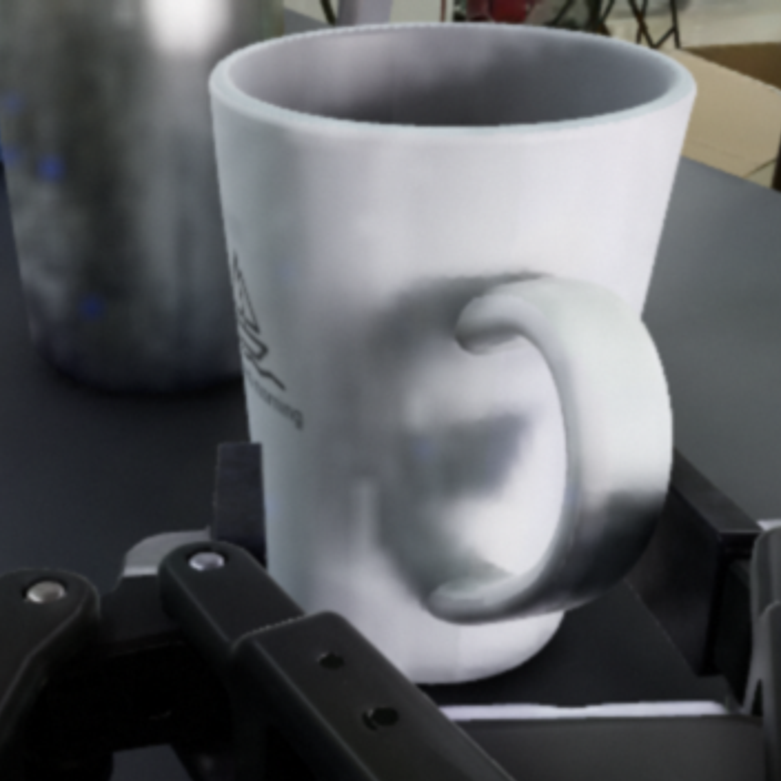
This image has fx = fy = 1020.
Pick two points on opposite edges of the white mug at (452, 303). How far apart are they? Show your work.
Real span: about 14.2 cm
Edges: (452, 22), (452, 682)
Span in the image = 682 - 22 = 660 px
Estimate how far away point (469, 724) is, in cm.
9.6
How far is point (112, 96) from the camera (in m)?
0.283
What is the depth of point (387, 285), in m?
0.167
